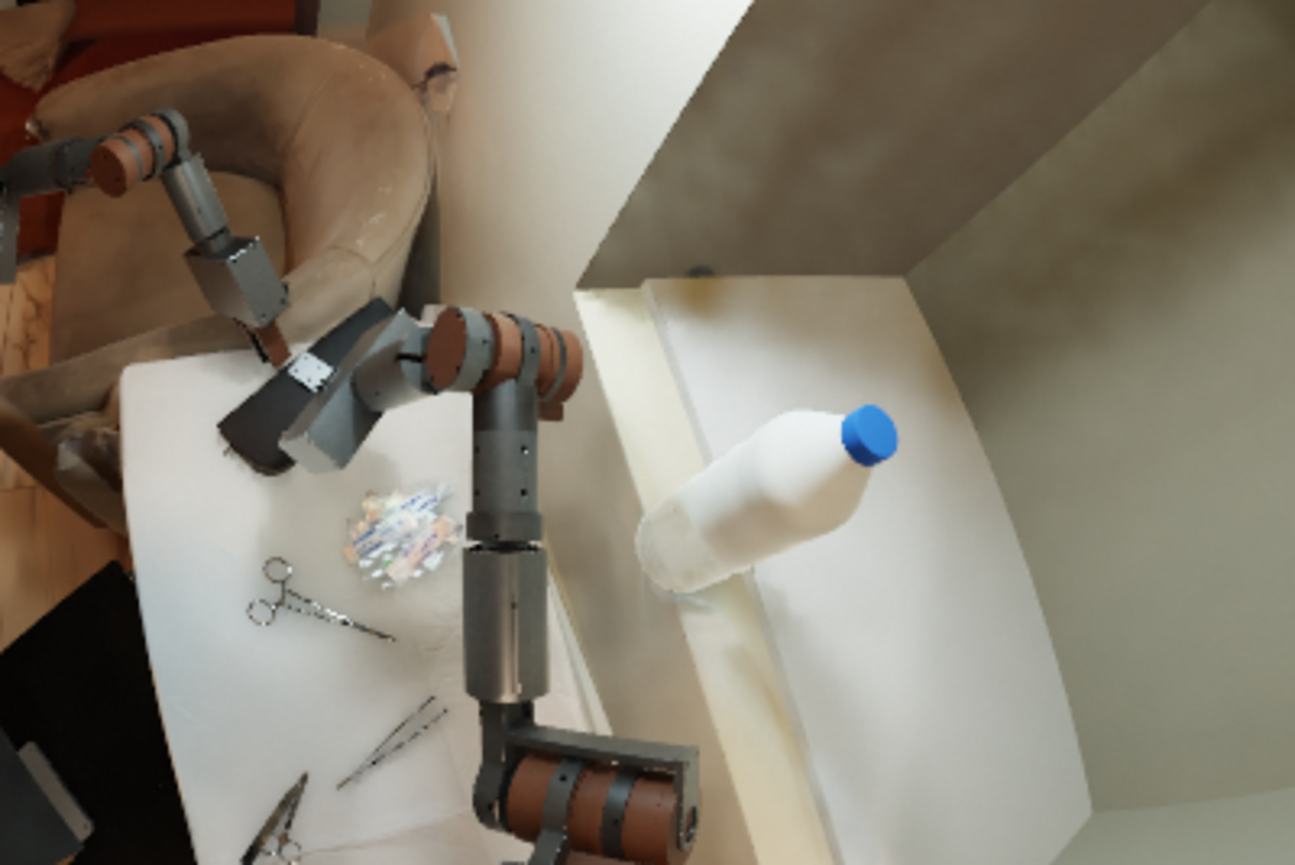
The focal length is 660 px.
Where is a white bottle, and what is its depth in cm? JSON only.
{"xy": [762, 481], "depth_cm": 36.8}
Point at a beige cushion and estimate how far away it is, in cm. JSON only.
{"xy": [30, 43], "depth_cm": 95.3}
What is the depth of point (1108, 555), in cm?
57.5
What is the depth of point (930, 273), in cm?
76.5
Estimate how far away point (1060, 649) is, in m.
0.63
